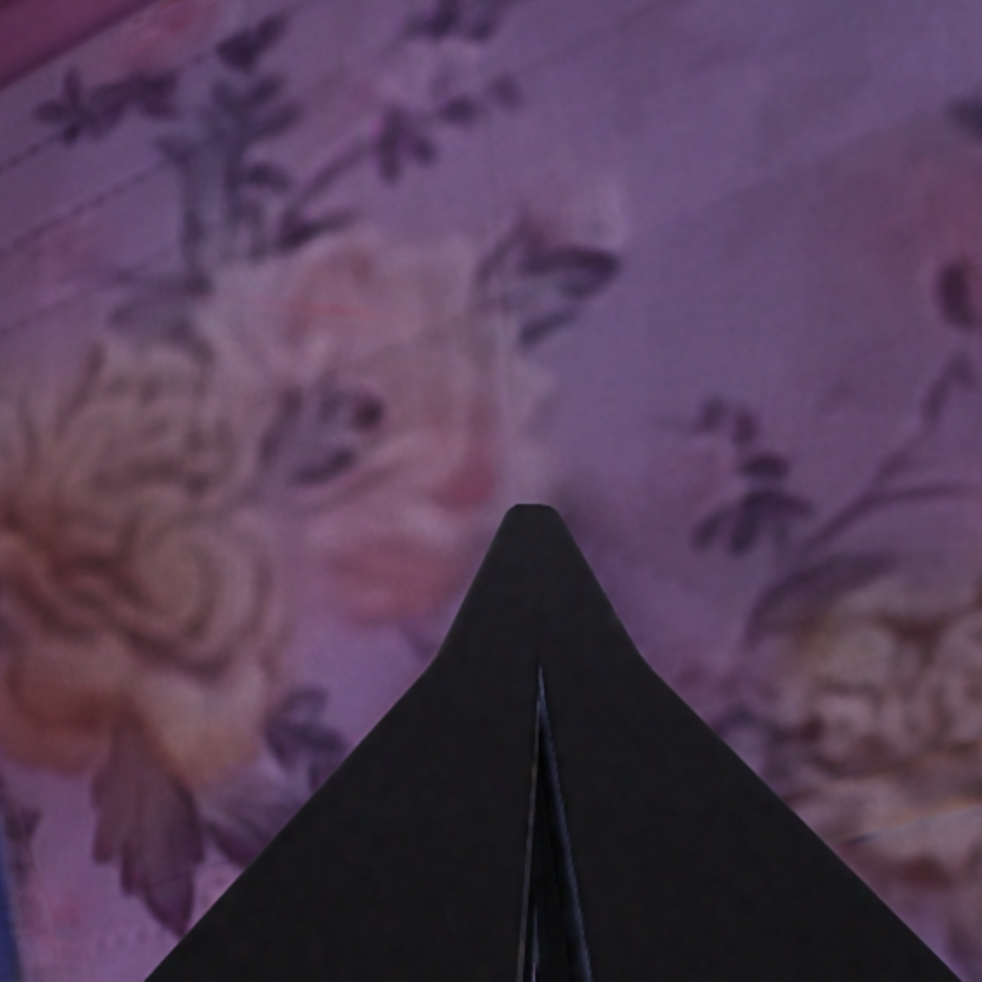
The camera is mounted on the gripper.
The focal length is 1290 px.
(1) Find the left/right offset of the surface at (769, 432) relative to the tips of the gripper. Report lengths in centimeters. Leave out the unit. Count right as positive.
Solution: +2.4
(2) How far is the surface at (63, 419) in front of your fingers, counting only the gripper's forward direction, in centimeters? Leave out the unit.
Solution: 3.1
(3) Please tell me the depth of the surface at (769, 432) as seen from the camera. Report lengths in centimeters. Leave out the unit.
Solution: 13.1
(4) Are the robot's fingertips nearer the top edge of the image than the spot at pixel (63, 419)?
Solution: no
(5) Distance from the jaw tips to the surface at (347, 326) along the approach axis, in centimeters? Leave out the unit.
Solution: 2.8
